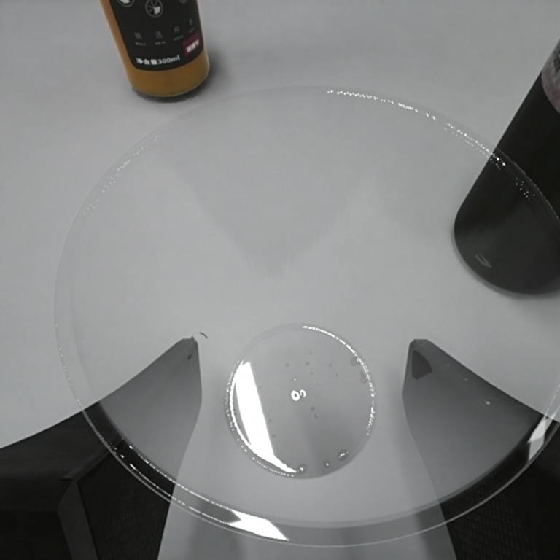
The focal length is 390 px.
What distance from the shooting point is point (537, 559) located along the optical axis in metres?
0.057

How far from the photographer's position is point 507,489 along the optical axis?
65 millimetres

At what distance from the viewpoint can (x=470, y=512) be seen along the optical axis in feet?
0.259

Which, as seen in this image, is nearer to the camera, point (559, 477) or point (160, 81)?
point (559, 477)

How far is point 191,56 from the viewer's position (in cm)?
23.1

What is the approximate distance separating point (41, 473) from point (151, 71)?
232mm

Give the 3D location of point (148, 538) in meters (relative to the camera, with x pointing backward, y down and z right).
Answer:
(-0.082, 0.054, -0.028)

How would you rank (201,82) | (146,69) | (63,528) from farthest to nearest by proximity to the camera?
1. (201,82)
2. (146,69)
3. (63,528)

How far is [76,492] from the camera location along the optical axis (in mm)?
54

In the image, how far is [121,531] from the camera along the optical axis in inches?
2.70

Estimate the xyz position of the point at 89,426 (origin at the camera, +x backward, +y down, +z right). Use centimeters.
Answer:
(-7.3, 2.8, -3.6)

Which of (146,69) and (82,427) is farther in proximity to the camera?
(146,69)

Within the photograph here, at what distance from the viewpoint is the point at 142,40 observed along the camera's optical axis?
213 mm

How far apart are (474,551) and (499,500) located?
0.018 metres

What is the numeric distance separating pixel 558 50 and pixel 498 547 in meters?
0.133

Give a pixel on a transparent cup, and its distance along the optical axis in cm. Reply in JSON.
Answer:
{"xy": [246, 249], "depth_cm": 11.0}

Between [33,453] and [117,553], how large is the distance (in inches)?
0.89

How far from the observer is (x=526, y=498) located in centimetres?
6.0
